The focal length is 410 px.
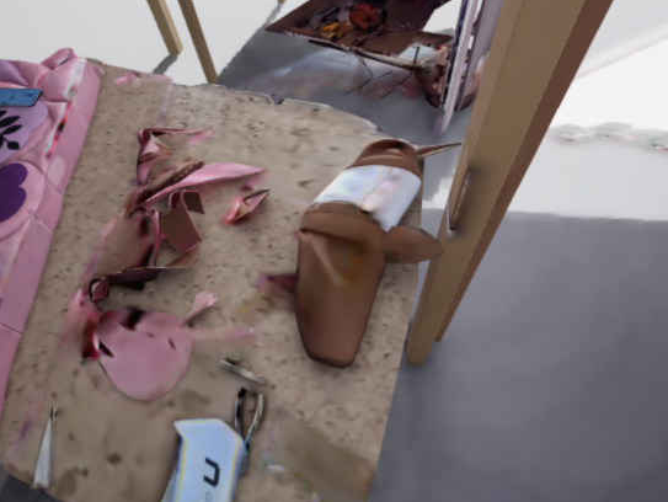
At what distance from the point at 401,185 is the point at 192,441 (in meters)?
0.693

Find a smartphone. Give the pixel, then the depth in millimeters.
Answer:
(1, 100), 1203 millimeters

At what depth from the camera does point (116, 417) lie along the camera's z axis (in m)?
0.806

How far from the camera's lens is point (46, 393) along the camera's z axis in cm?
83.8

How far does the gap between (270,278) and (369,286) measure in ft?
0.805

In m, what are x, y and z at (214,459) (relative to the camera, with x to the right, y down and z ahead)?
(-0.213, 0.370, 0.721)

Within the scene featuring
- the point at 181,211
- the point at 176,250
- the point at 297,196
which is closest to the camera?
the point at 181,211

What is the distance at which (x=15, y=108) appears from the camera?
119.3cm

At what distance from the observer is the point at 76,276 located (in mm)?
986

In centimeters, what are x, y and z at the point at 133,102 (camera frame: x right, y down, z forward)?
(-67.6, -50.0, 133.2)

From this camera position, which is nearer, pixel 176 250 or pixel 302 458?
pixel 302 458

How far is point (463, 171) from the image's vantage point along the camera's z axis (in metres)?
0.810

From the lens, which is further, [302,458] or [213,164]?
[213,164]

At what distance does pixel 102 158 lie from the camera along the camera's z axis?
1.201 m

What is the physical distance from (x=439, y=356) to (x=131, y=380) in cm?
132.2

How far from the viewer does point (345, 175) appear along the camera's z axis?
3.312 ft

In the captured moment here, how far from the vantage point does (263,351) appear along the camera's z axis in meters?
0.863

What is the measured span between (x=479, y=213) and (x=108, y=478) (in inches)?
34.89
